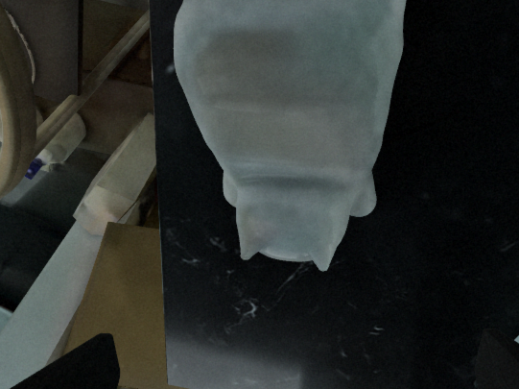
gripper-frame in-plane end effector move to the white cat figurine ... Right 2 millimetres / up 34 millimetres.
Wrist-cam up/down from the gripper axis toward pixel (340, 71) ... Up.
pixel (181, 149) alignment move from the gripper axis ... Left 74 millimetres / down 13 millimetres.
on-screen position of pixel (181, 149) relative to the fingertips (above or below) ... Above.
